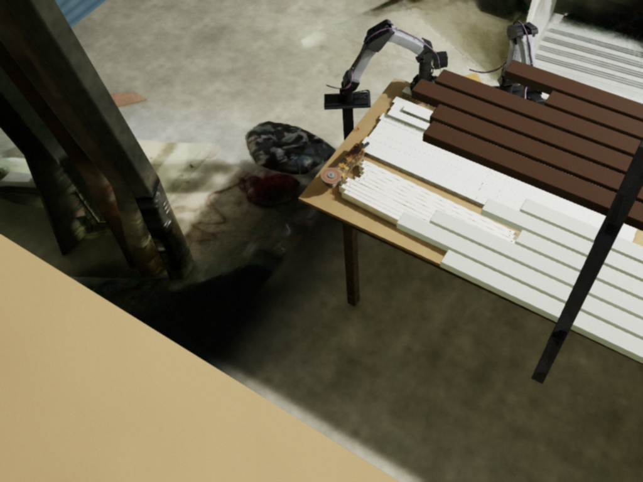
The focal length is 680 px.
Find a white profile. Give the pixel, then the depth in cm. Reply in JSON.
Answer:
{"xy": [360, 201], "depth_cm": 290.1}

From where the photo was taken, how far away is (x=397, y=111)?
10.488ft

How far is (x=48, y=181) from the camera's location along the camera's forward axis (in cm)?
356.8

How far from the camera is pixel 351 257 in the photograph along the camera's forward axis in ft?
10.609

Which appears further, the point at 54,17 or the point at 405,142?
the point at 405,142

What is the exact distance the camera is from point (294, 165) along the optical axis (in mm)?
4159

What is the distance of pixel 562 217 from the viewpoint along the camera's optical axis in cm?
167.4

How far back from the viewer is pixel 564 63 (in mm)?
4531

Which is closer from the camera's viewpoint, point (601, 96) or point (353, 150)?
point (601, 96)

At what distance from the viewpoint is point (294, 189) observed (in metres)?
4.083

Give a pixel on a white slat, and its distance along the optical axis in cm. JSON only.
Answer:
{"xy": [377, 153], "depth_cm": 307.9}

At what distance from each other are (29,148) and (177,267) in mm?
953

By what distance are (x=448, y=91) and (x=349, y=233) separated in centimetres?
172.4

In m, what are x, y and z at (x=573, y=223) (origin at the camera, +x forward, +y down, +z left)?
(1.663, -0.044, -0.617)

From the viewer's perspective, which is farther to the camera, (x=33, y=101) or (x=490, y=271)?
(x=33, y=101)

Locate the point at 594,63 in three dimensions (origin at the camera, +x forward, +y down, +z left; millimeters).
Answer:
(4515, -1179, -1813)

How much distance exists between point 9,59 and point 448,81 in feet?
6.177

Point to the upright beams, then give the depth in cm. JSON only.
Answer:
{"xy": [55, 91], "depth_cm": 264.7}

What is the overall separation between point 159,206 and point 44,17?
1.192m

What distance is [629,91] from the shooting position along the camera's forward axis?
4350mm
